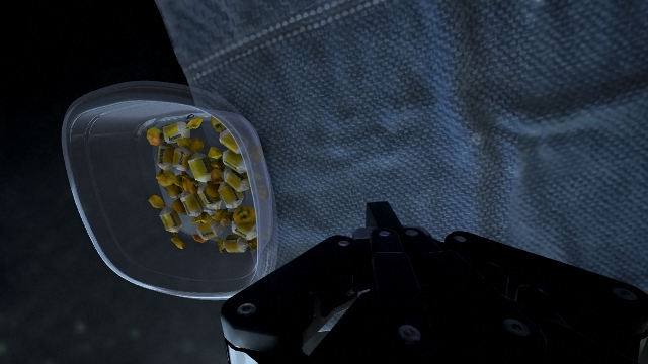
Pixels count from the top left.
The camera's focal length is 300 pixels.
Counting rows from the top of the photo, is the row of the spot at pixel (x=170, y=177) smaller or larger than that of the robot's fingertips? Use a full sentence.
The row number is smaller for the spot at pixel (x=170, y=177).
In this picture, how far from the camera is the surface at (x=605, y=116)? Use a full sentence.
The distance between the lens and the surface at (x=605, y=116) is 203 mm.
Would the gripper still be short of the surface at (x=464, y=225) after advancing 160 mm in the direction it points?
No.
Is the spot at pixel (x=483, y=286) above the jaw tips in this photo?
No.
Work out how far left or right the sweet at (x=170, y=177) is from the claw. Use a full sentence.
The arm's lateral step to align the jaws with the sweet at (x=170, y=177) is 164 mm left.
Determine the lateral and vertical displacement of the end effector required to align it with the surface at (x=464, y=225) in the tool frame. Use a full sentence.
The alignment correction needed for the surface at (x=464, y=225) in the end effector's frame is 87 mm right and 38 mm down.
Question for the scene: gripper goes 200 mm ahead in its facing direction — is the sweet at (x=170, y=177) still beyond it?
No.
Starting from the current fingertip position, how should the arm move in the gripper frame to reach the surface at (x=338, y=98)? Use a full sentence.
Relative to the gripper's fingertips, the surface at (x=338, y=98) is positioned 16 mm left, 63 mm up and 84 mm forward.
